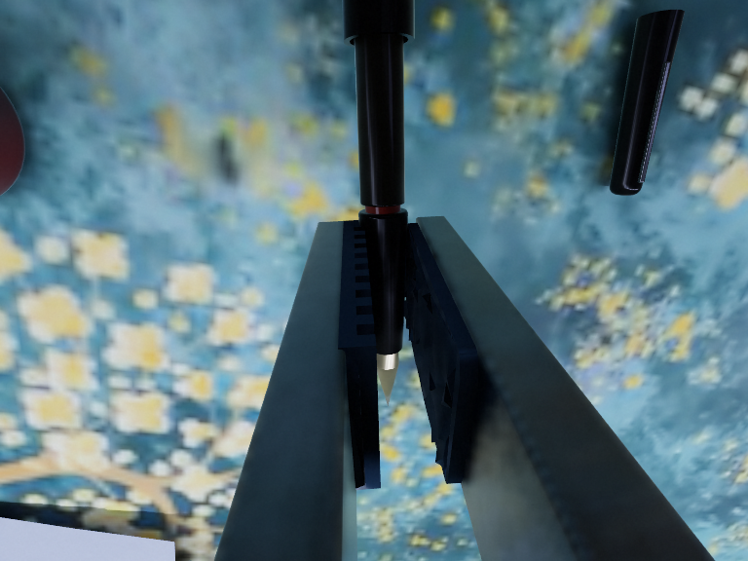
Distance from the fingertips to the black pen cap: 11.4 centimetres.
